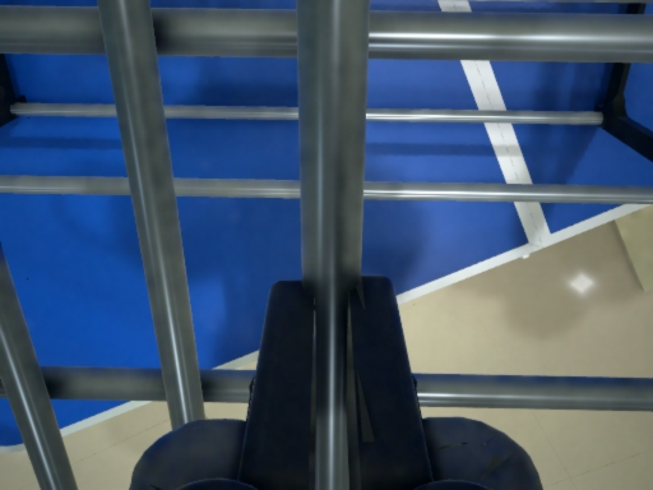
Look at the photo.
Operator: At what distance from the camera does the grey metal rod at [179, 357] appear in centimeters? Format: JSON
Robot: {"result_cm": 12}
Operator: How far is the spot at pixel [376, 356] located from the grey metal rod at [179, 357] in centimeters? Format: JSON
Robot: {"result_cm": 7}
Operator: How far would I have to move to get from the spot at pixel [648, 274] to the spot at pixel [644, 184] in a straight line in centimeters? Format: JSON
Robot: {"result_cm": 101}
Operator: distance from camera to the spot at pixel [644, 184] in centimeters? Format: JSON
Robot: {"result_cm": 42}
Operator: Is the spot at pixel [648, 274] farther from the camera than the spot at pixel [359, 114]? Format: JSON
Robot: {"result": true}
